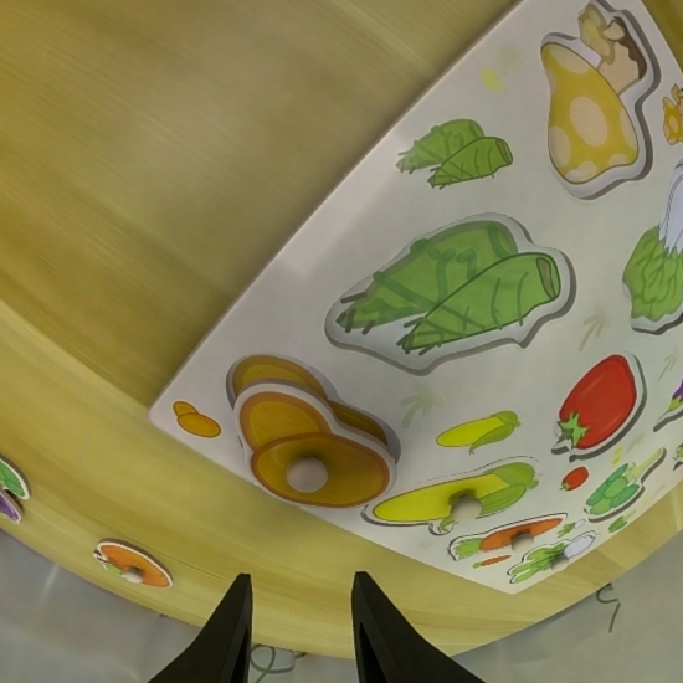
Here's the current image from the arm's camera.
The TCP, moving up or down in the tool frame to center on the white vegetable puzzle board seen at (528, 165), needs to go 0.115 m up.
The side offset from the fingertips to the white vegetable puzzle board works out to 0.058 m right.
For the fingertips to be even with point (246, 311), the arm must advance 0.029 m.
In my own camera frame, to point at point (246, 311) I have to go up.
